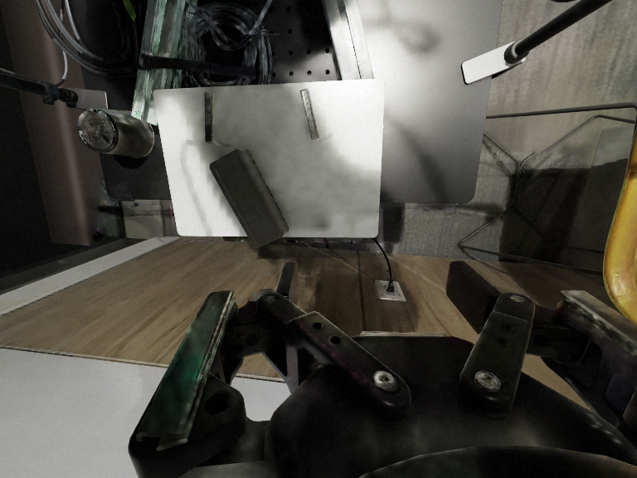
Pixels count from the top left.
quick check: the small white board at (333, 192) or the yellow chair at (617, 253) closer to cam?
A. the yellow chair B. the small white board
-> B
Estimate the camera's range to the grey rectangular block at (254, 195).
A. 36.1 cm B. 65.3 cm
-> A
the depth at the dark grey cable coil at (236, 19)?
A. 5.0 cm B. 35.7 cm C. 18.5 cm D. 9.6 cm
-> B
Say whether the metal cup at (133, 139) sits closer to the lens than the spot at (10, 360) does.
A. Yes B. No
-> A
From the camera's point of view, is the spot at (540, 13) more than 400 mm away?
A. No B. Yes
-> B
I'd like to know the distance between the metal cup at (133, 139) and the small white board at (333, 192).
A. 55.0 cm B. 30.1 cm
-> B
